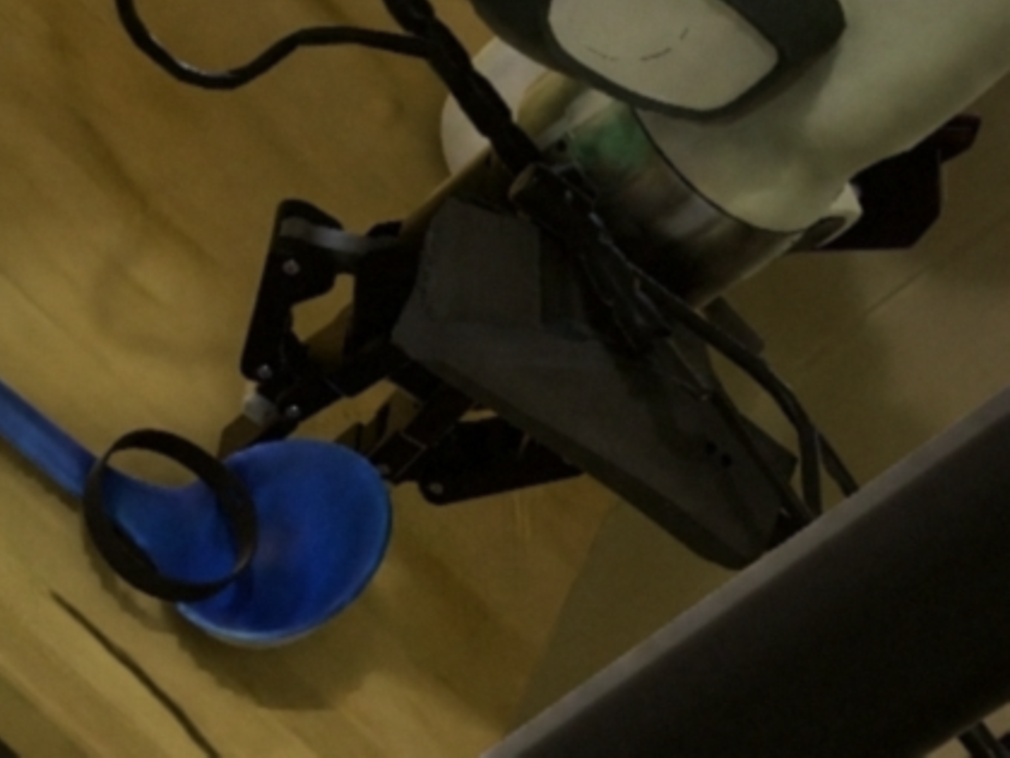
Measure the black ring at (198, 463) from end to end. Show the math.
True size ≈ 5.7 cm
Edge pixels: (105, 452), (232, 579)
Size in the image = sqrt((232 - 105)^2 + (579 - 452)^2) = 180 px
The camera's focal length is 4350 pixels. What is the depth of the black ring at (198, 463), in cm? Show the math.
Depth = focal length * true size / size in the image = 4350 * 5.7 / 180 = 137.8 cm
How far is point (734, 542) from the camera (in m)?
1.30
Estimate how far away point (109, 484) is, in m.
1.39
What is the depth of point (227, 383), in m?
1.48
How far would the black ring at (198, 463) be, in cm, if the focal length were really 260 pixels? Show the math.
Depth = focal length * true size / size in the image = 260 * 5.7 / 180 = 8.2 cm
